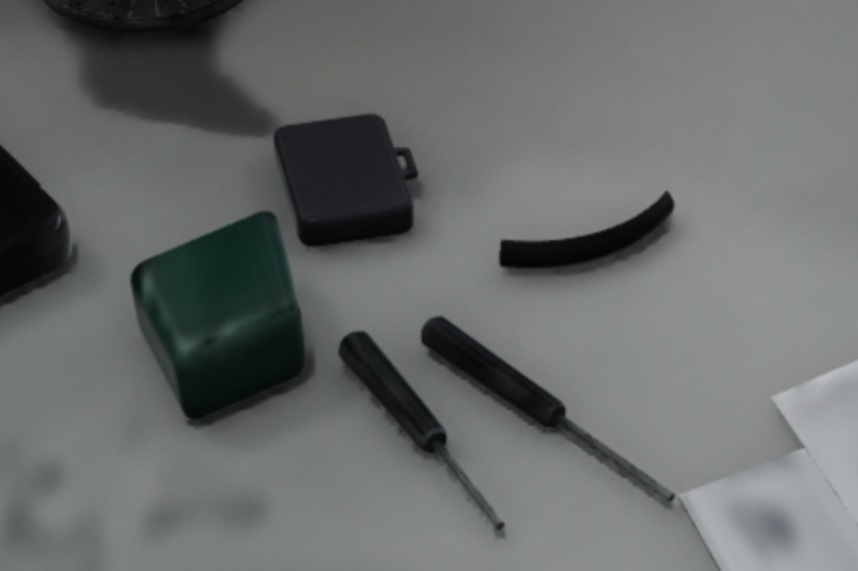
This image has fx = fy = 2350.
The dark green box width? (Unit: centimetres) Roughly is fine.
About 4 cm across.

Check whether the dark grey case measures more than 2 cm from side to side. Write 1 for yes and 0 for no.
1

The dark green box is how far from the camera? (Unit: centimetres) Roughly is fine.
54 cm, roughly.

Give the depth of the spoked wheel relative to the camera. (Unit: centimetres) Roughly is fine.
It's roughly 67 cm from the lens.

